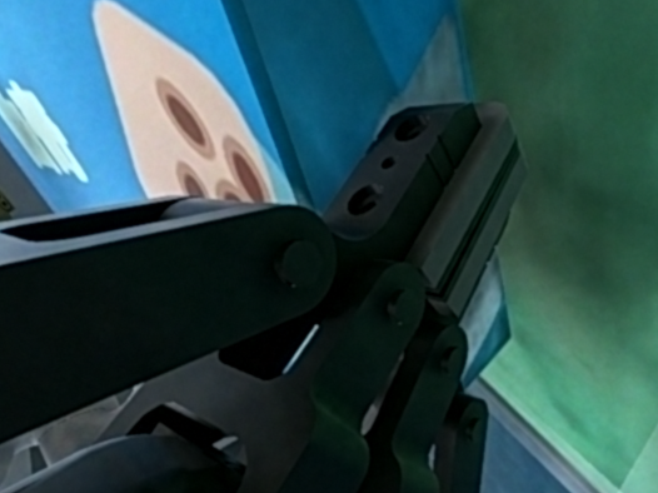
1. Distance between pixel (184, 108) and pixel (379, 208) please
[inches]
1.7 inches or so.
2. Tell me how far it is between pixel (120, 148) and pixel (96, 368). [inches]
Roughly 3.8 inches in a straight line.
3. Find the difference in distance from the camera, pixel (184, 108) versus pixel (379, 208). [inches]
1.0 inches behind.
